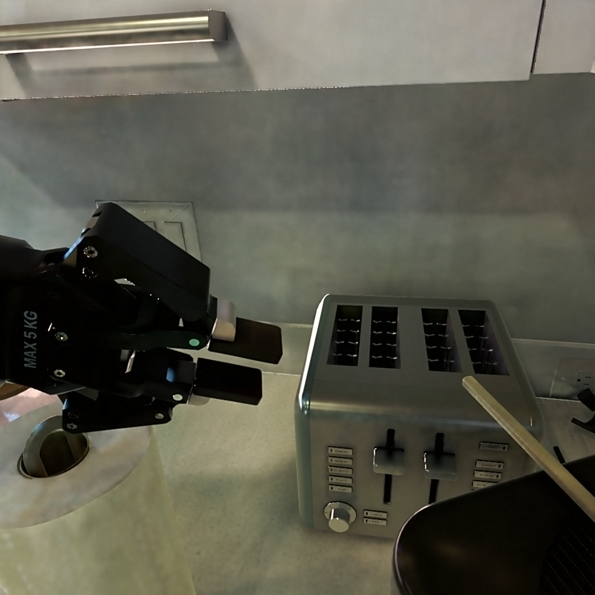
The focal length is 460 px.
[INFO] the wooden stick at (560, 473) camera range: 19.9 cm
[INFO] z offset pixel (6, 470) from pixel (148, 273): 10.4 cm
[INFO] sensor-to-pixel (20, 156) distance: 74.4 cm
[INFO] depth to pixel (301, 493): 53.7 cm
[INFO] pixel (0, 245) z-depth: 19.9 cm
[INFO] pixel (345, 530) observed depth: 51.5 cm
